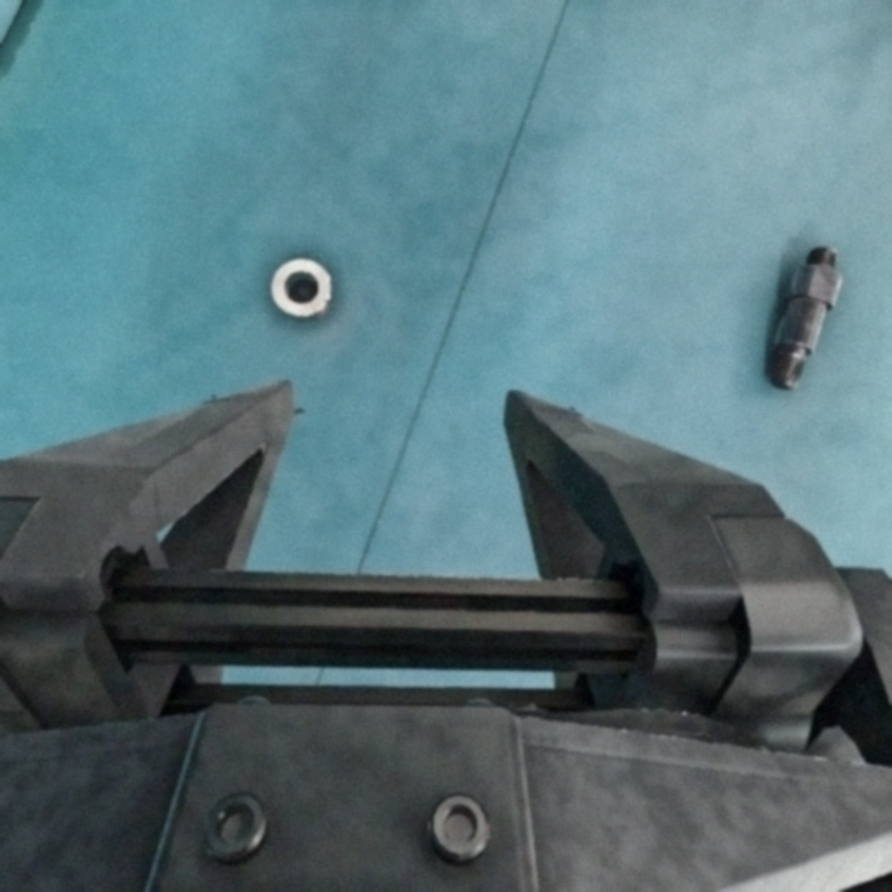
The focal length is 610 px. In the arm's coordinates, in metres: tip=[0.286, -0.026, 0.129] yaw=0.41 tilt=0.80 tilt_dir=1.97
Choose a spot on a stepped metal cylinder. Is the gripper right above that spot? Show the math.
Stepped metal cylinder: at (800, 319)
Spot straight below the gripper: (403, 448)
Error right in the image ≈ 0.175 m
Error up in the image ≈ 0.062 m
Image right, in the arm's axes = (cos(yaw), sin(yaw)) = (cos(0.41), sin(0.41)) = (0.917, 0.399)
Image up, in the arm's axes = (-sin(yaw), cos(yaw)) = (-0.399, 0.917)
Move = error right * image right + error up * image up = 0.175 * (0.917, 0.399) + 0.062 * (-0.399, 0.917) = (0.136, 0.127) m
Target = tip + move = (0.286, -0.026) + (0.136, 0.127) = (0.422, 0.101) m
Length of the move = sqrt(0.136^2 + 0.127^2) = 0.186 m
Lined up (within 0.02 m)? 0.186 >= 0.02, so no
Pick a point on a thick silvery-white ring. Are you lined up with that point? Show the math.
Thick silvery-white ring: at (316, 310)
Spot straight below the gripper: (403, 448)
Error right in the image ≈ -0.040 m
Error up in the image ≈ 0.057 m
Image right, in the arm's axes = (cos(yaw), sin(yaw)) = (cos(0.41), sin(0.41)) = (0.917, 0.399)
Image up, in the arm's axes = (-sin(yaw), cos(yaw)) = (-0.399, 0.917)
Move = error right * image right + error up * image up = -0.040 * (0.917, 0.399) + 0.057 * (-0.399, 0.917) = (-0.059, 0.036) m
Target = tip + move = (0.286, -0.026) + (-0.059, 0.036) = (0.227, 0.010) m
Length of the move = sqrt((-0.059)^2 + 0.036^2) = 0.069 m
Lined up (within 0.02 m)? 0.069 >= 0.02, so no
